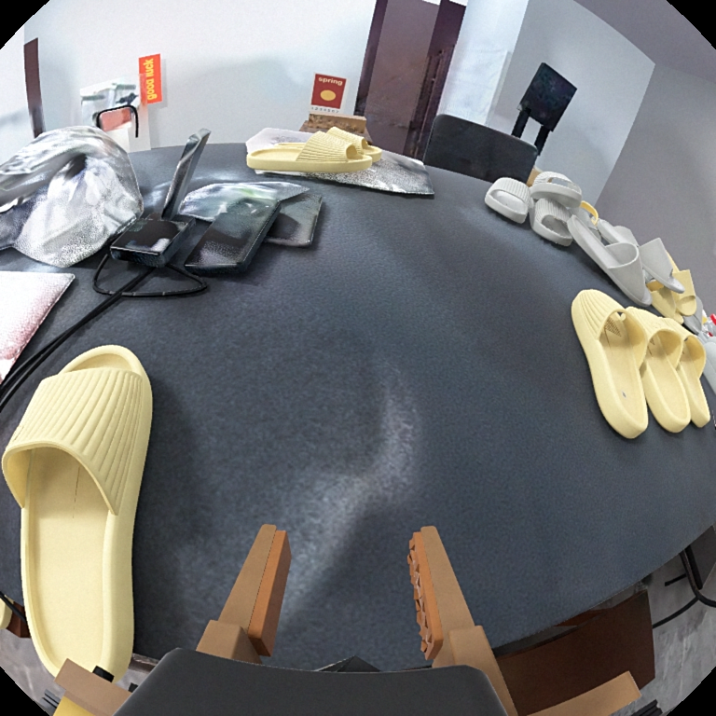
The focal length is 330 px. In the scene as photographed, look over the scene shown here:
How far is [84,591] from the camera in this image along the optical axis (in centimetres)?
10.8

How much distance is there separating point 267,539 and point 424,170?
0.844 m

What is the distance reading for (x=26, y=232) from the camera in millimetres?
293

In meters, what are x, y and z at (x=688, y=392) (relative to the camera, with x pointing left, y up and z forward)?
(-0.519, -0.053, 0.320)

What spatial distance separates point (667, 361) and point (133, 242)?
786 millimetres

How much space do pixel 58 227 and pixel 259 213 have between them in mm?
302

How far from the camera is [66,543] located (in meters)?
0.123

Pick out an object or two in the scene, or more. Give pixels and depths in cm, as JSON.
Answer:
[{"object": "large grey slipper", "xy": [613, 262], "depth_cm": 56.5}, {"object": "large crumpled bag", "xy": [61, 218], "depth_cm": 28.4}, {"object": "small crumpled bag", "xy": [245, 200], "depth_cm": 39.2}, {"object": "black upright stand", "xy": [185, 164], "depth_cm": 30.8}]

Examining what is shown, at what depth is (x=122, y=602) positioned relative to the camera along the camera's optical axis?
0.368 feet

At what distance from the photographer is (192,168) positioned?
13.38 inches

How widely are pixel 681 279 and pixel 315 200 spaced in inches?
36.28

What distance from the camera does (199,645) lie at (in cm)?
3.9

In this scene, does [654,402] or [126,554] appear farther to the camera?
[654,402]

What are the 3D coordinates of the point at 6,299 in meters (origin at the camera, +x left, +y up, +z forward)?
(0.451, 0.075, 0.236)

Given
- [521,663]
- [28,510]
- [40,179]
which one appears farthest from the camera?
[521,663]

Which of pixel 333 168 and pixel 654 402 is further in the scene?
pixel 333 168

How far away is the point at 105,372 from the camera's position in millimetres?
172

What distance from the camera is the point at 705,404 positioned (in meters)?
0.320
